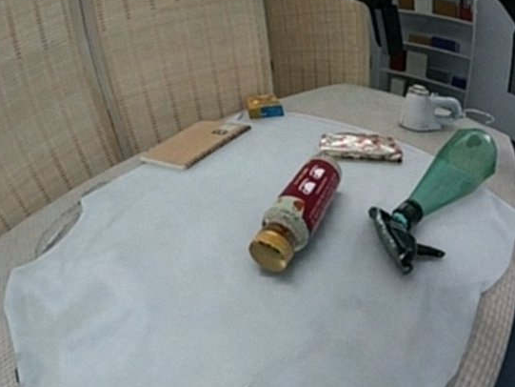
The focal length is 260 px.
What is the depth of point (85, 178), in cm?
57.3
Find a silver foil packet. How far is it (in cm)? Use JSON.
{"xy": [350, 149], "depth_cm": 40.3}
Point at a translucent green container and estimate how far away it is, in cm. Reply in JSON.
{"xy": [463, 171], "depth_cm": 25.4}
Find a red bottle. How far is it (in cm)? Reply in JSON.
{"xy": [303, 203], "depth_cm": 25.4}
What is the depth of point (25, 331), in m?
0.215
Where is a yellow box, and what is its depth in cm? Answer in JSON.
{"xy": [270, 109], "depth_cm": 59.6}
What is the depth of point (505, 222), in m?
0.252
